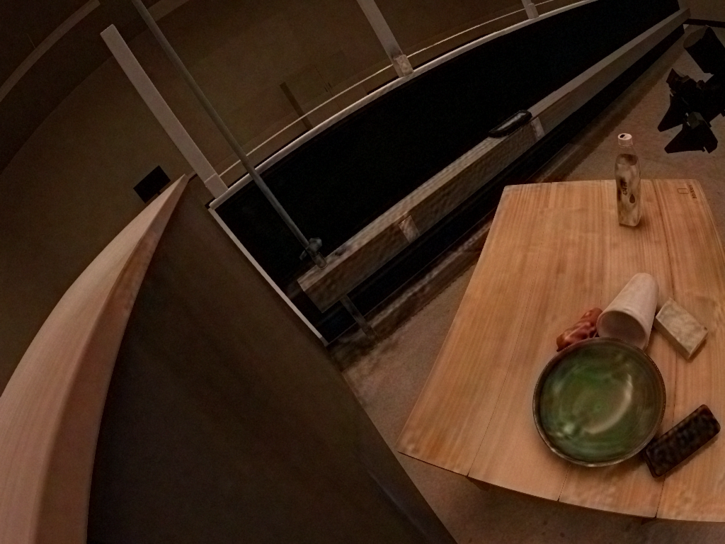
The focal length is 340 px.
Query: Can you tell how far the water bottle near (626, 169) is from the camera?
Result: Approximately 0.510 m.
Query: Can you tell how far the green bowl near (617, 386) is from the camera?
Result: Approximately 0.397 m.
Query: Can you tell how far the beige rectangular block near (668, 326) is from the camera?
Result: Approximately 0.387 m.
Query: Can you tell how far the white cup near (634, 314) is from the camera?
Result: Approximately 0.380 m.
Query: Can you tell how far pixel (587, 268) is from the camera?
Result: Approximately 0.590 m.
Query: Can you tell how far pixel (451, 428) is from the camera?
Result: Approximately 0.514 m.
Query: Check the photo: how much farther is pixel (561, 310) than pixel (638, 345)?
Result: Close to 0.152 m.
